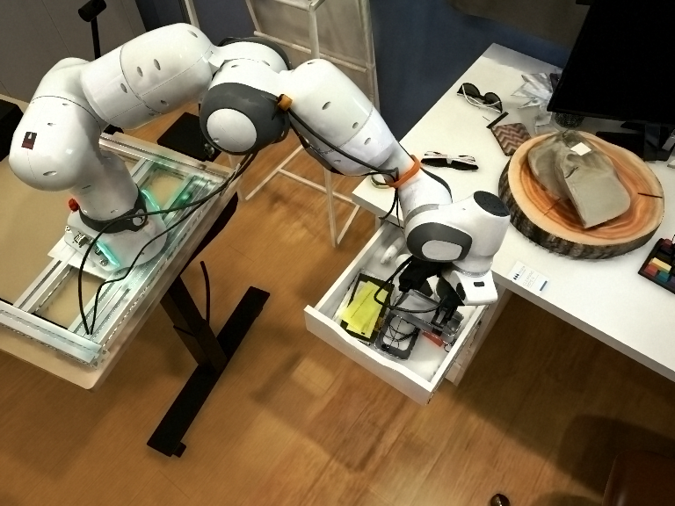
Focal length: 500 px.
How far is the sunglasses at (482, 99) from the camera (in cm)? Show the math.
Physical size ≈ 13.2 cm
Endpoints: (458, 89), (501, 107)
Apparent size = √((501 - 458)² + (107 - 89)²) = 47 px
Depth = focal length · physical size / apparent size = 500 · 13.2 / 47 = 140.4 cm
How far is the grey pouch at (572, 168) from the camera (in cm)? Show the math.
Physical size ≈ 24.6 cm
Endpoints: (544, 139), (618, 215)
Apparent size = √((618 - 544)² + (215 - 139)²) = 106 px
Depth = focal length · physical size / apparent size = 500 · 24.6 / 106 = 116.0 cm
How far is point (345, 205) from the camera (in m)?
2.178
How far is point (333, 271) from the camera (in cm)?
199.2
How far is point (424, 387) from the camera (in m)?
1.017
